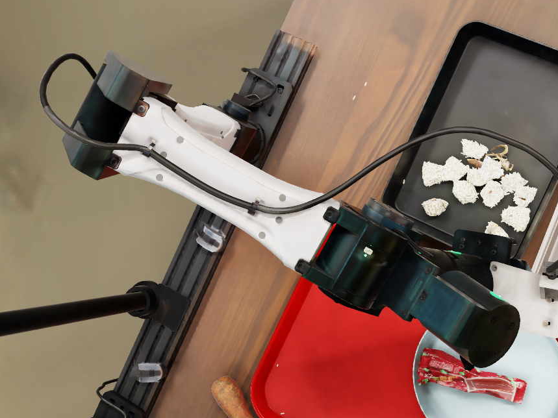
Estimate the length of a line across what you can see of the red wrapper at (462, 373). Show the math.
True size: about 13.1 cm
Opposite edges: (418, 365), (526, 385)
Size in pixels = sqrt((526 - 418)^2 + (385 - 365)^2) = 110 px
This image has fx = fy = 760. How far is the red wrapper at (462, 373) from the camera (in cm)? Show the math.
Depth = focal length * true size / size in pixels = 760 * 13.1 / 110 = 90.5 cm
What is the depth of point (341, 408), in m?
1.00
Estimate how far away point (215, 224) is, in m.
1.06
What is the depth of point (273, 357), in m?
1.03
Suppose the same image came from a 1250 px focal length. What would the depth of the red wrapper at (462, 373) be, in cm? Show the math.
Depth = focal length * true size / size in pixels = 1250 * 13.1 / 110 = 148.9 cm
